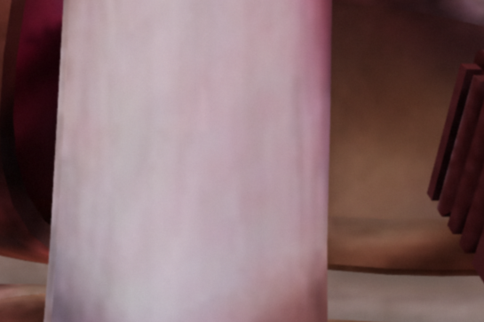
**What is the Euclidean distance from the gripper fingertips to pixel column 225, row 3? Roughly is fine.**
2cm.

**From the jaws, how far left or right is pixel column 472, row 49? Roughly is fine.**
Right by 7cm.

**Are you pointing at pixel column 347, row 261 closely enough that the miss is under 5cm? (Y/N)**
N.

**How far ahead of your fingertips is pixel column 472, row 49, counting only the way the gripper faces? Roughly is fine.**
6cm.

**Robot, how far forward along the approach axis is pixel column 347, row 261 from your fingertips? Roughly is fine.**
4cm.

